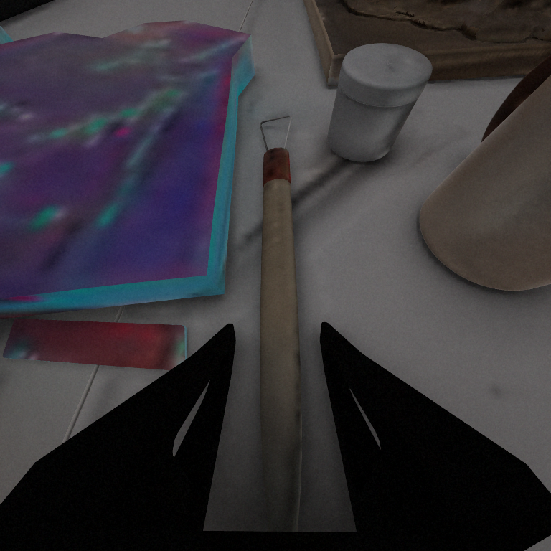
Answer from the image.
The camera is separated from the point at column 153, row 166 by 13 cm.
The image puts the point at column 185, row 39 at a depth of 20 cm.
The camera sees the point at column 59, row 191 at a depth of 13 cm.
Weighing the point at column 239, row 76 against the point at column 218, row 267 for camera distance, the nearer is the point at column 218, row 267.
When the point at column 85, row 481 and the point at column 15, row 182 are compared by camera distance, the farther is the point at column 15, row 182.
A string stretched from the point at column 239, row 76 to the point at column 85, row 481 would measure 31 cm.
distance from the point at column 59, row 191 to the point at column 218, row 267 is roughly 12 cm
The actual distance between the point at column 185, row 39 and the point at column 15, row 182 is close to 22 cm.
